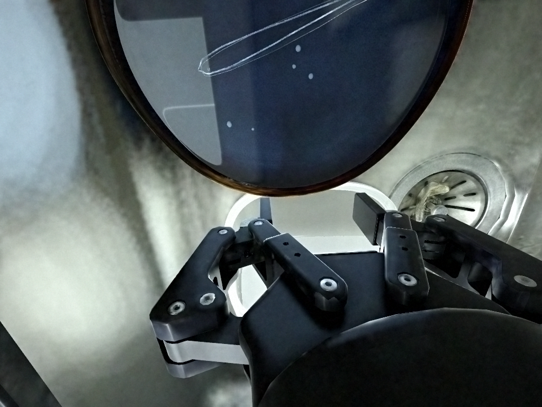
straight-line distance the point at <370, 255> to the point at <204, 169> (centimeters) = 12.4
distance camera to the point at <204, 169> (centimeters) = 16.7
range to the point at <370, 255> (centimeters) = 9.7
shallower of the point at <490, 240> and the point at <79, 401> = point at <490, 240>
